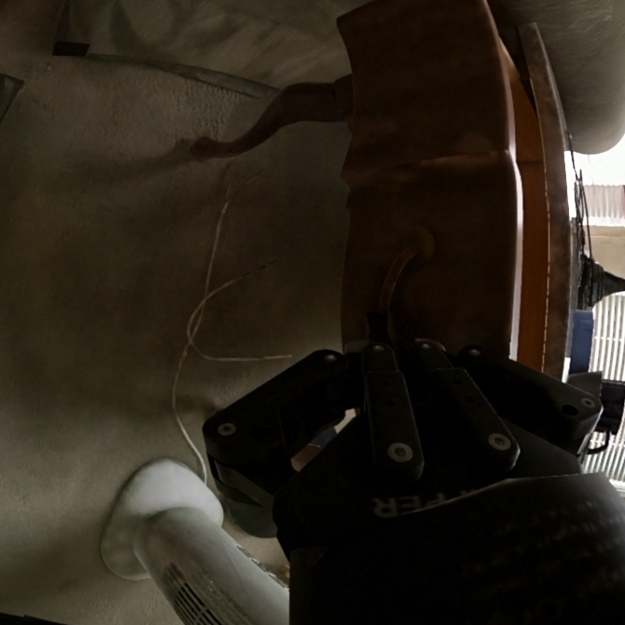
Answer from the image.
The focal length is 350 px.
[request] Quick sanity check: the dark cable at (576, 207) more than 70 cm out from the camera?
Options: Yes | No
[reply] No
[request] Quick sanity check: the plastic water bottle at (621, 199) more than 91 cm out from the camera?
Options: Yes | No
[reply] No
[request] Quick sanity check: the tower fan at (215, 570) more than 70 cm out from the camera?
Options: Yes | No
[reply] No
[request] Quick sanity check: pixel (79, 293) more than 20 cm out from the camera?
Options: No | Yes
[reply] Yes
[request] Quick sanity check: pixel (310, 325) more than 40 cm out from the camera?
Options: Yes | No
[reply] Yes
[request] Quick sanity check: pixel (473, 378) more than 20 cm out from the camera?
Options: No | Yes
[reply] No
